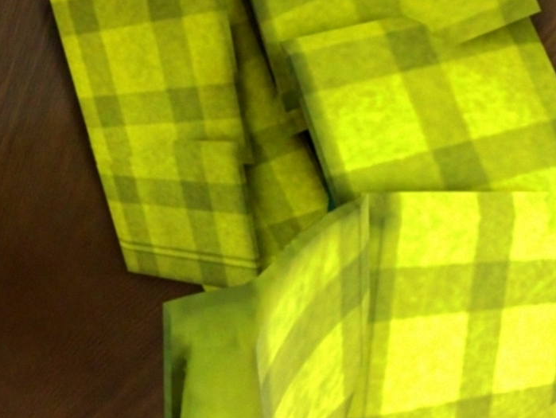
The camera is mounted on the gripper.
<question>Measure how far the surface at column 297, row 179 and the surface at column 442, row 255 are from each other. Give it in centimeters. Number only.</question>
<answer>9.1</answer>
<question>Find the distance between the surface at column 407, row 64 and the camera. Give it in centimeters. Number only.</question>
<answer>18.2</answer>
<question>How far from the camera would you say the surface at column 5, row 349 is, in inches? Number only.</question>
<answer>13.8</answer>
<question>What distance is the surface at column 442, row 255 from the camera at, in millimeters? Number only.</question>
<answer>157</answer>
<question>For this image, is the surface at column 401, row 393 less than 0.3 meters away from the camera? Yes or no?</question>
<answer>yes</answer>
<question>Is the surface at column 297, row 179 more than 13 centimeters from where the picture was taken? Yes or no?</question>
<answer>yes</answer>
